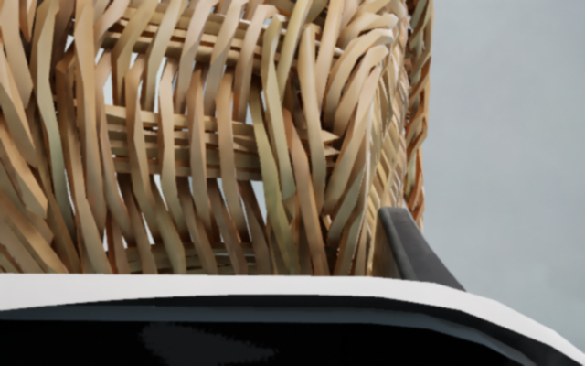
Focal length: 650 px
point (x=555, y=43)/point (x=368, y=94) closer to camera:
point (x=368, y=94)
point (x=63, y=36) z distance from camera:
11cm
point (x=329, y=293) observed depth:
2cm
